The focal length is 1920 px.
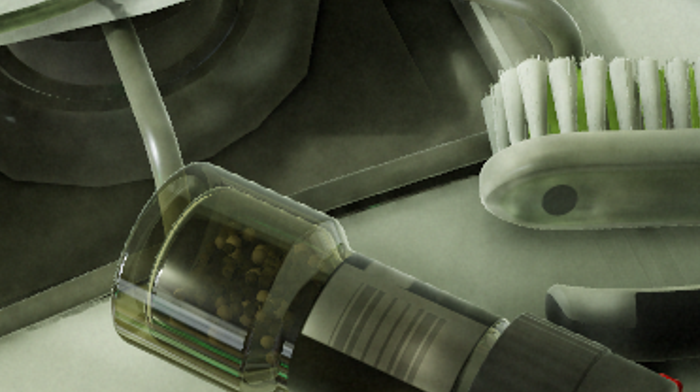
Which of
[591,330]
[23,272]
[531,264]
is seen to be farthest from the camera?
[23,272]

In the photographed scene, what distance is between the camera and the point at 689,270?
449mm

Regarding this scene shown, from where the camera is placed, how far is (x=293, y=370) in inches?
15.90

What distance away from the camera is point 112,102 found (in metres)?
0.50

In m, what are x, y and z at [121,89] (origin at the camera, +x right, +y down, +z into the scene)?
(-0.061, -0.028, 0.511)

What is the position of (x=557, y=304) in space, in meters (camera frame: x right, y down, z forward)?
(0.046, 0.024, 0.423)

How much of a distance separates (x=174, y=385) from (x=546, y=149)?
0.327 ft

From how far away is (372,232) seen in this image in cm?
46.0

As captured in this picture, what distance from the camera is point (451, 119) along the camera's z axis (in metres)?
0.50

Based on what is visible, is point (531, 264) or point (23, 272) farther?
point (23, 272)

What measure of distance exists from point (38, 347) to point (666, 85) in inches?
6.22

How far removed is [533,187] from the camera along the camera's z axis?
17.10 inches

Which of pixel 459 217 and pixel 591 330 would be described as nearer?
pixel 591 330

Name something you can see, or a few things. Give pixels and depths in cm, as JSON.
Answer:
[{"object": "scrub brush", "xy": [691, 147], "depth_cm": 42.6}]

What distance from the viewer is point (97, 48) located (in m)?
0.50

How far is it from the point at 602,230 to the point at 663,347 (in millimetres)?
44

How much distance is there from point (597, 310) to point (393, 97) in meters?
0.11

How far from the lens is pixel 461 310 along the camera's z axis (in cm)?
40.1
